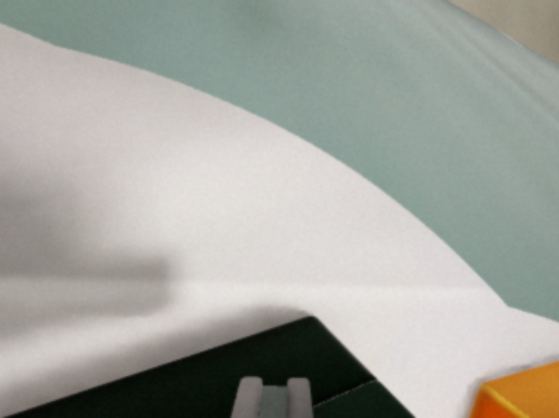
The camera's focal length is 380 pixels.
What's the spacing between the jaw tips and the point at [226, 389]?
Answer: It measures 1.4in.
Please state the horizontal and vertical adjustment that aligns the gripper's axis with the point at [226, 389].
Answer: Shift 0.6in to the left and 0.7in down.
